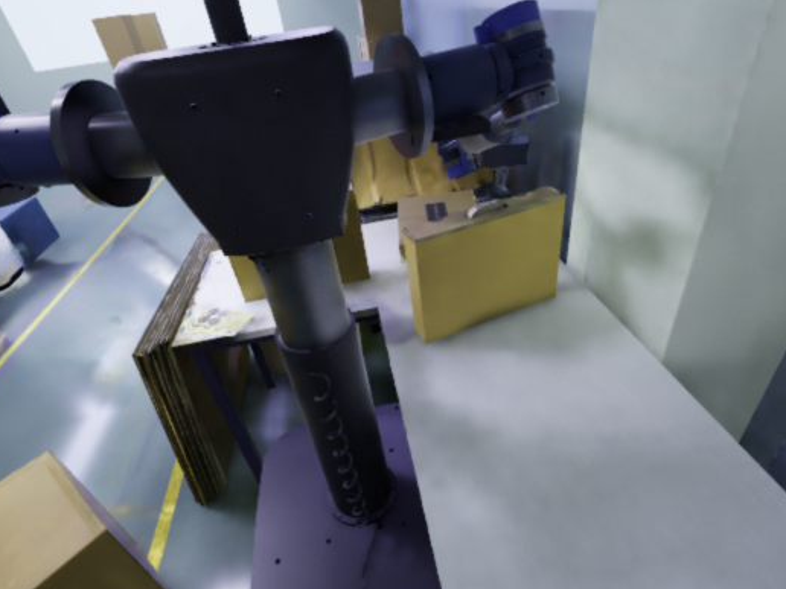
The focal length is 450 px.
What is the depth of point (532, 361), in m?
1.082
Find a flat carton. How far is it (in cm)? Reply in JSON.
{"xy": [148, 367], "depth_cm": 129.6}
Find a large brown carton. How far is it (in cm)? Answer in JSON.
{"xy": [34, 574], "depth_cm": 98.1}
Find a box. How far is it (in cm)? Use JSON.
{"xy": [517, 273], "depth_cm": 117.3}
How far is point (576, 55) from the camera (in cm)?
175.3
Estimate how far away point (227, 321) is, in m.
1.359
